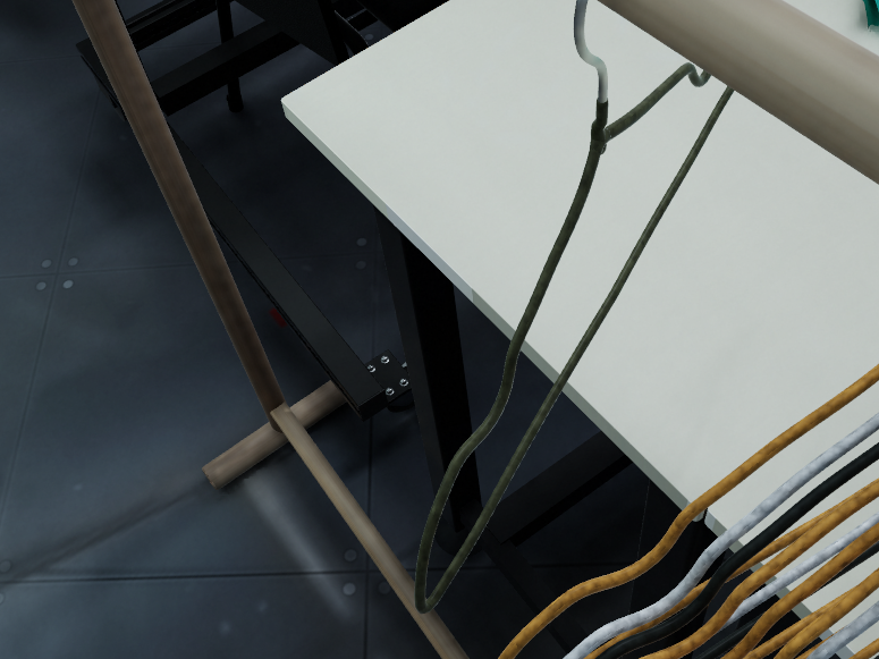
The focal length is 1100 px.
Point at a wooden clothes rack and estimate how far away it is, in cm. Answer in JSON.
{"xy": [812, 85], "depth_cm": 25.9}
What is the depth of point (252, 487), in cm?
145.9
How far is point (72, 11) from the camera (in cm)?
209.0
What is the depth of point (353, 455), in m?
1.466
